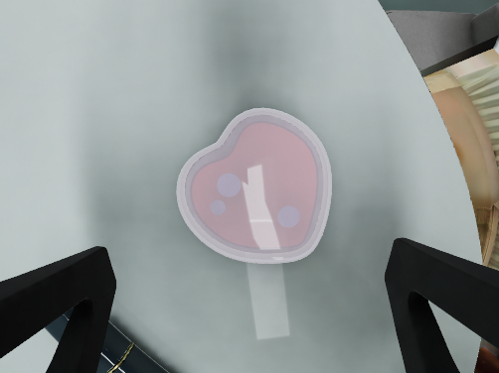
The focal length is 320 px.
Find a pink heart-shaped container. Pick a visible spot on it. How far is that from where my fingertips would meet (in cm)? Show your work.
Where the fingertips would meet: pixel (248, 268), depth ≈ 7.8 cm
Pink heart-shaped container: pixel (280, 180), depth ≈ 10.4 cm
Ahead = object depth - fingertip depth = 10.4 - 7.8 = 2.6 cm
Right of the fingertips ≈ 1.0 cm
Down from the fingertips ≈ -2.1 cm
Straight-line distance = sqrt(ahead^2 + right^2 + down^2) = sqrt(2.6^2 + 1.0^2 + (-2.1)^2) = 3.5 cm
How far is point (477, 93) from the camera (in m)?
0.246
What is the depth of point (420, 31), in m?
0.635
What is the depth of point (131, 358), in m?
0.107
